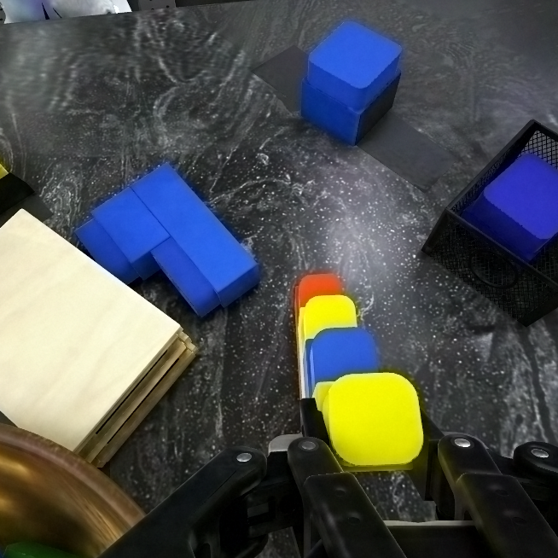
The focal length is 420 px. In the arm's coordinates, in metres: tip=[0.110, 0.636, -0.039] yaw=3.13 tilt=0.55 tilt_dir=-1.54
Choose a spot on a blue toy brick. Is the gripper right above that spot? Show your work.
Blue toy brick: at (358, 78)
Spot straight below the gripper: (350, 422)
Offset right in the picture ≈ 0.039 m
Offset up in the picture ≈ 0.282 m
Picture right, in the arm's axes = (cos(yaw), sin(yaw)) = (cos(3.13), sin(3.13)) = (-1.000, 0.012)
Picture up, in the arm's axes = (-sin(yaw), cos(yaw)) = (-0.012, -1.000)
Move = offset right · picture right + offset up · picture up = 0.039 · (-1.000, 0.012) + 0.282 · (-0.012, -1.000) = (-0.042, -0.282) m
New position = tip + move = (0.110, 0.636) + (-0.042, -0.282) = (0.068, 0.354) m
Length of the move = √((-0.042)² + (-0.282)²) = 0.285 m
Lined up (within 0.02 m)? 0.285 ≥ 0.02, so no
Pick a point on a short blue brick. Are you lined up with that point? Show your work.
Short blue brick: at (112, 233)
Spot straight below the gripper: (350, 422)
Offset right in the picture ≈ -0.163 m
Offset up in the picture ≈ 0.164 m
Picture right, in the arm's axes = (cos(yaw), sin(yaw)) = (cos(3.13), sin(3.13)) = (-1.000, 0.012)
Picture up, in the arm's axes = (-sin(yaw), cos(yaw)) = (-0.012, -1.000)
Move = offset right · picture right + offset up · picture up = -0.163 · (-1.000, 0.012) + 0.164 · (-0.012, -1.000) = (0.161, -0.166) m
New position = tip + move = (0.110, 0.636) + (0.161, -0.166) = (0.271, 0.470) m
Length of the move = √(0.161² + (-0.166)²) = 0.231 m
Lined up (within 0.02 m)? 0.231 ≥ 0.02, so no
